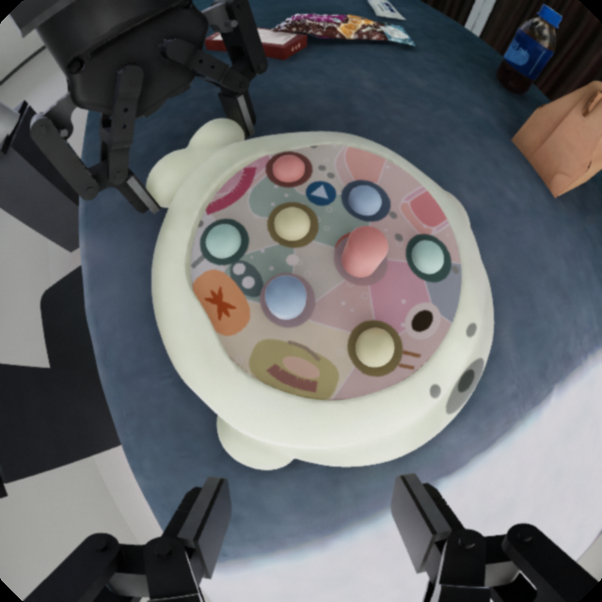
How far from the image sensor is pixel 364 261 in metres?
0.112

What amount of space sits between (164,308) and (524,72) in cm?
49.8

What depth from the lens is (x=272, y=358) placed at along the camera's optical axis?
12.2cm

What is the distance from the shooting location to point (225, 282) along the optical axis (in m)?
0.129

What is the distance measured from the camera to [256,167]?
145 millimetres

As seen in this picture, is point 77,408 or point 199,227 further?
point 77,408

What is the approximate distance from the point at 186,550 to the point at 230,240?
12.5 cm

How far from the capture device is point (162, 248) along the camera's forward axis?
0.137m

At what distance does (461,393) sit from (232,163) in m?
0.184

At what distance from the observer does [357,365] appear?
0.398ft

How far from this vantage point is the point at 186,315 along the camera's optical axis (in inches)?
4.92

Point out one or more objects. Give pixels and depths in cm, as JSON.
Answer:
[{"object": "drink bottle", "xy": [518, 74], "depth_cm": 21.6}, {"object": "brown cardboard carry box", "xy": [578, 148], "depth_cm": 15.0}]

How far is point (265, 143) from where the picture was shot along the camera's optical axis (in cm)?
15.1

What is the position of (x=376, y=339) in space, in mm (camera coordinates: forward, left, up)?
(118, -33, -16)

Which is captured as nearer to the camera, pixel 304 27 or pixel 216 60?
pixel 216 60

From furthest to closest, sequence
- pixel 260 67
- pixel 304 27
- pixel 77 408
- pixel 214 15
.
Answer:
1. pixel 77 408
2. pixel 304 27
3. pixel 260 67
4. pixel 214 15

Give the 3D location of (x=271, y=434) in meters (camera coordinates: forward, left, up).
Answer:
(0.122, 0.014, -0.062)

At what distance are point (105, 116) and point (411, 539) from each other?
24.5cm
